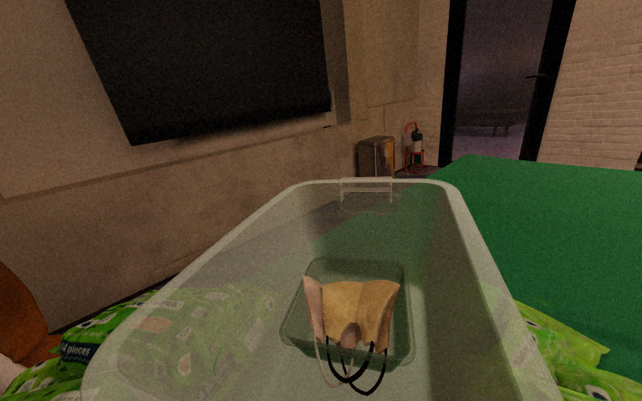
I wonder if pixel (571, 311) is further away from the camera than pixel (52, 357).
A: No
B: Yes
A
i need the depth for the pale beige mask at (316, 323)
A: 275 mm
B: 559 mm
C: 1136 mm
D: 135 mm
A
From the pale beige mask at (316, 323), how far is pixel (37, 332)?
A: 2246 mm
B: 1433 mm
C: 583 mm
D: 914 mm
D
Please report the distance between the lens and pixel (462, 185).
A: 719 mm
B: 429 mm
A
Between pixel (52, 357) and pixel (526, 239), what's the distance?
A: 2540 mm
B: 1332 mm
B
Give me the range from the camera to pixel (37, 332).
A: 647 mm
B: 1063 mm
A
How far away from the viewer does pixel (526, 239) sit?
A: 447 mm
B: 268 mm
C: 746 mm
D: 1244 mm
A
